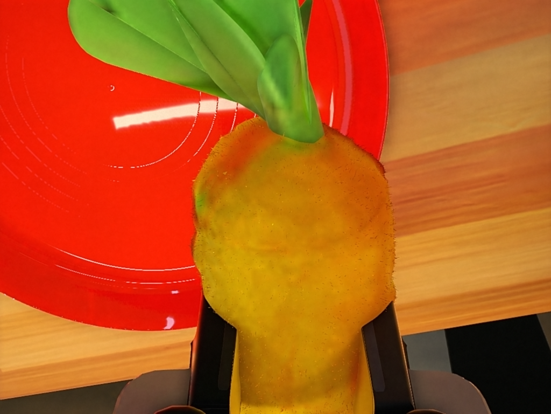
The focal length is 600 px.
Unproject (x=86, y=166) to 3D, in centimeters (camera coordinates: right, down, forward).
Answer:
(-6.8, -1.5, 21.8)

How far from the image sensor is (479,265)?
224 mm

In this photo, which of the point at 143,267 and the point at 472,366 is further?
the point at 472,366

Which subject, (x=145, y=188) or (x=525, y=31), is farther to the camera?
(x=145, y=188)

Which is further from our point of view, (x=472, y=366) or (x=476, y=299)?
(x=472, y=366)

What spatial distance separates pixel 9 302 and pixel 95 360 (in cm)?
4.5

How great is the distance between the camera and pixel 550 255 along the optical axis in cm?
21.8

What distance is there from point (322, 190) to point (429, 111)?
0.369 feet

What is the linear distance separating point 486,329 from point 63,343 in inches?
14.93

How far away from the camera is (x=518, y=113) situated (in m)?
0.20

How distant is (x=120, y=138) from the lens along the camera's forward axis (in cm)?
21.1

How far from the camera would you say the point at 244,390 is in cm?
11.6

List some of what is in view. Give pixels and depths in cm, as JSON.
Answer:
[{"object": "orange carrot toy", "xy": [261, 269], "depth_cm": 9.9}]

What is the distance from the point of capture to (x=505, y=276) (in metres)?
0.22

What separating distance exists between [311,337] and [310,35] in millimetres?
114

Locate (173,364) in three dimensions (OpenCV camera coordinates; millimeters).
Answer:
(-45, 69, 265)

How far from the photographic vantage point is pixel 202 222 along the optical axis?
0.346 ft

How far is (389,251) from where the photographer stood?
10.8 centimetres
